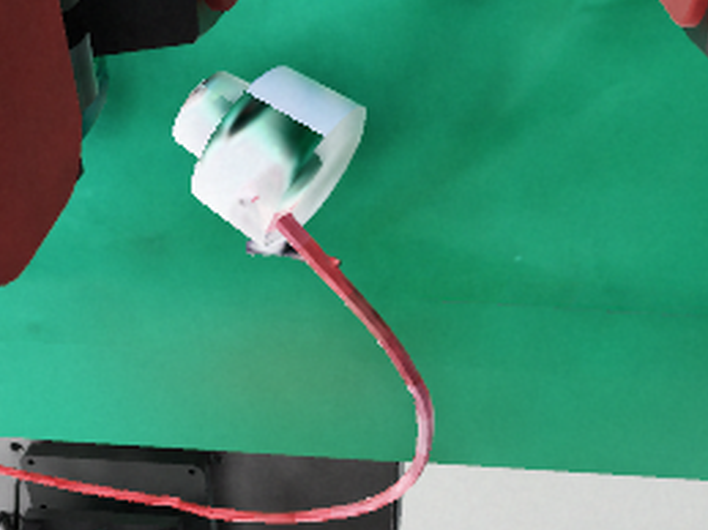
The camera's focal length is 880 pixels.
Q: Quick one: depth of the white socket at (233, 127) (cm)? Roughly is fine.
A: The distance between the lens and the white socket at (233, 127) is 17 cm.
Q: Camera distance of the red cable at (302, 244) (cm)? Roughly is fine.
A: The distance from the camera to the red cable at (302, 244) is 18 cm.
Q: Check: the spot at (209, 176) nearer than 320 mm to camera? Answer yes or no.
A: Yes
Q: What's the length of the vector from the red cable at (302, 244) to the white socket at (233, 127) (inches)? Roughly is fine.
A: The actual distance between the red cable at (302, 244) and the white socket at (233, 127) is close to 1 in.
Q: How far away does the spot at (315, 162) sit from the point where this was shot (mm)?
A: Along the camera's viewing axis, the spot at (315, 162) is 174 mm out.
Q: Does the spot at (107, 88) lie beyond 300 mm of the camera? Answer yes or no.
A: No
